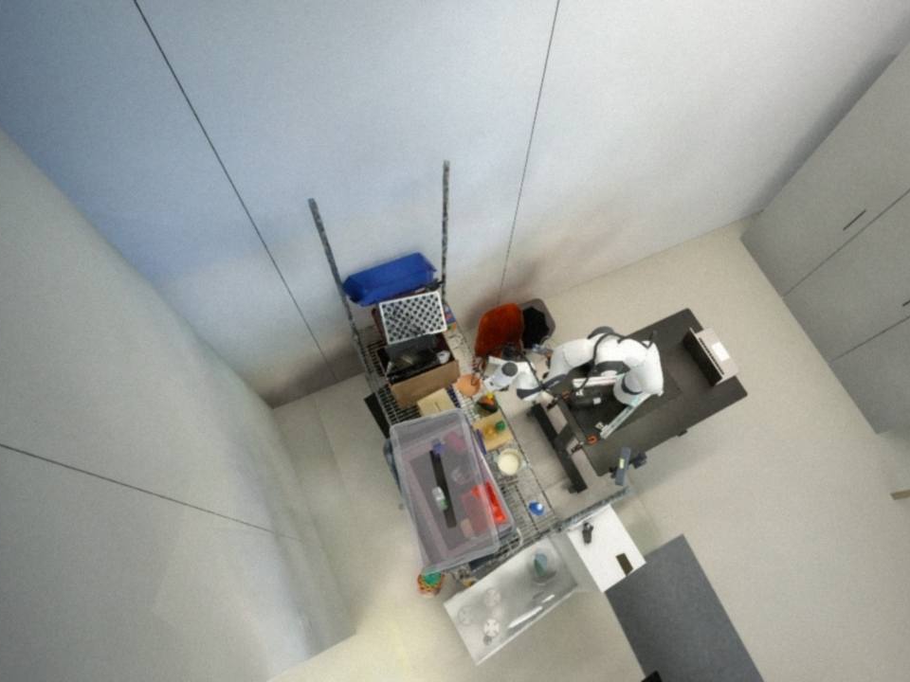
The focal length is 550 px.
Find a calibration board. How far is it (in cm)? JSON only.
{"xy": [413, 319], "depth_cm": 262.5}
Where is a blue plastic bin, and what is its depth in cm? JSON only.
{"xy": [355, 286], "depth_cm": 246.3}
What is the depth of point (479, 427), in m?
2.642
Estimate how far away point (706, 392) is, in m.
2.997
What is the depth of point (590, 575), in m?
2.466
